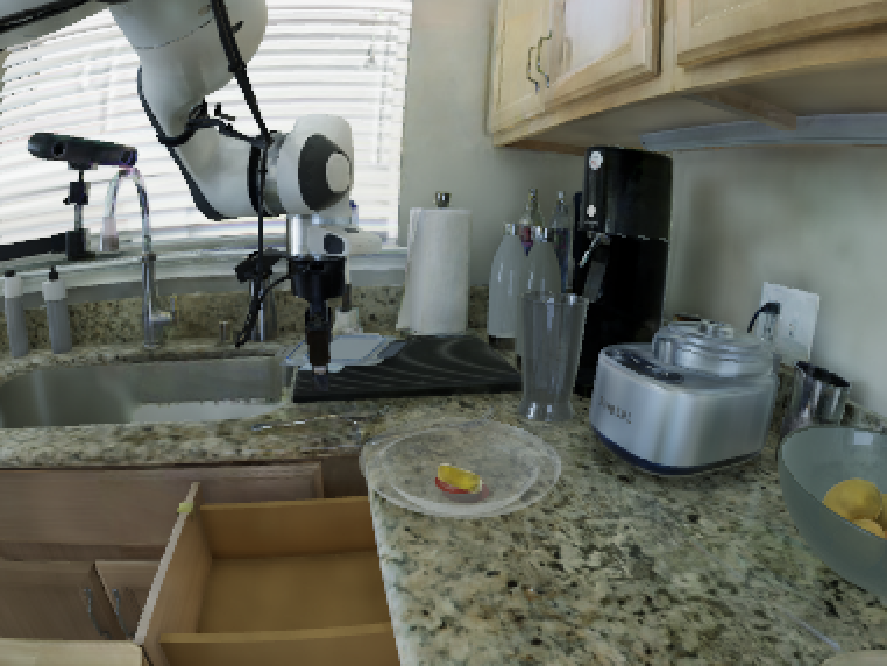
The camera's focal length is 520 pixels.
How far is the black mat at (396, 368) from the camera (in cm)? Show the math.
Actual size ~ 39.2 cm
Edge pixels: (296, 374), (509, 363)
Apparent size = sqrt((509 - 296)**2 + (374 - 363)**2) = 213 px
Distance from the camera = focal length * actual size / apparent size = 520 * 39.2 / 213 = 95.7 cm
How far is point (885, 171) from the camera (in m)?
0.533
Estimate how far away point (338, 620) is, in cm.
56.8
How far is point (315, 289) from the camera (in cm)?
61.1
